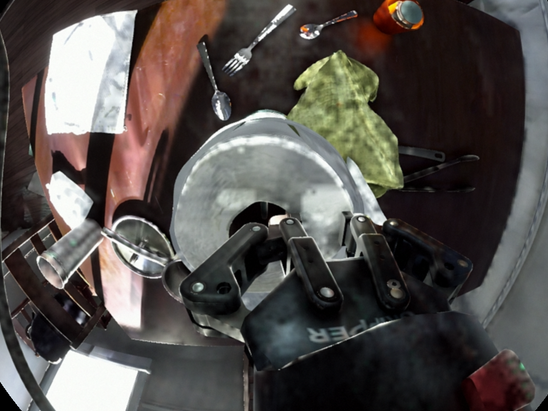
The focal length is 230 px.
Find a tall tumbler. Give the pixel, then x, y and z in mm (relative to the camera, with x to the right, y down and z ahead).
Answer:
(80, 237), at (-465, 81, 413)

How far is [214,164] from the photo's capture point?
125 mm

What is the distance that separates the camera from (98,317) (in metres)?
0.60

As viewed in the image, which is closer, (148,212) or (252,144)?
(252,144)

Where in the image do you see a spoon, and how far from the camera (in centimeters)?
(313, 31), 33.1 centimeters

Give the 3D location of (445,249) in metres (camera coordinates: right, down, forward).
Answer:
(0.087, 0.023, 0.092)

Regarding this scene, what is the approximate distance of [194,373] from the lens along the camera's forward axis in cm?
107.1

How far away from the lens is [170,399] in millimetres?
888

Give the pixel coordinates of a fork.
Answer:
(244,55)

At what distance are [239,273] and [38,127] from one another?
2.384 feet

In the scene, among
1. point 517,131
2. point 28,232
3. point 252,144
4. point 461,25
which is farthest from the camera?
point 28,232

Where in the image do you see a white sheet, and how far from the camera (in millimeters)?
(98, 104), 365 millimeters

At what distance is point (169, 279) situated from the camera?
19.05 inches

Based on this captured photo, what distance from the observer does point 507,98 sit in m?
0.35

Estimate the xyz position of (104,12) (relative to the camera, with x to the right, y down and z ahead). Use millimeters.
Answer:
(-1032, -1142, 748)

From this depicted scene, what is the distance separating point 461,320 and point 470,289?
1041mm

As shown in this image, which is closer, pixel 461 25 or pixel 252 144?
pixel 252 144

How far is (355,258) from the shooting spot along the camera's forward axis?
3.91 inches

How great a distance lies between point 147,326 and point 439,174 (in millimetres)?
1027

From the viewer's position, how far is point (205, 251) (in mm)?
148

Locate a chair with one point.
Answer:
[36,291]

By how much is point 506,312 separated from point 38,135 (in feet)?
5.53
